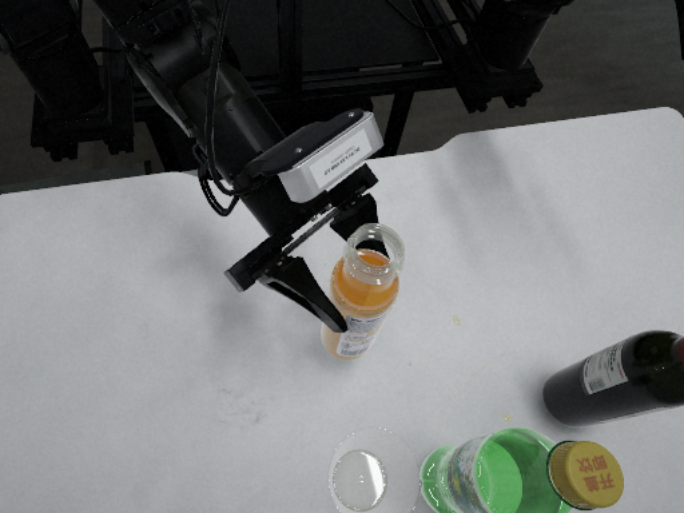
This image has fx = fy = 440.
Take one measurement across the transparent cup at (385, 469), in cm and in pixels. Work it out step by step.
Actual size ≈ 7.7 cm
Edges: (328, 469), (420, 469)
Size in pixels = 420 - 328 = 92 px
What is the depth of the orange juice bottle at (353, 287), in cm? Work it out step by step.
Actual size ≈ 5.2 cm
Edges: (330, 276), (392, 307)
Size in pixels = √((392 - 330)² + (307 - 276)²) = 69 px
Distance = focal length · actual size / size in pixels = 440 · 5.2 / 69 = 33.2 cm
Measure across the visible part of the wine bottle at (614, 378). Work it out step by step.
Actual size ≈ 6.6 cm
Edges: (608, 347), (624, 419)
Size in pixels = √((624 - 608)² + (419 - 347)²) = 74 px
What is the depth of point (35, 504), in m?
0.391
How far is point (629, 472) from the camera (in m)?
0.449
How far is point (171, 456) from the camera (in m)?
0.418
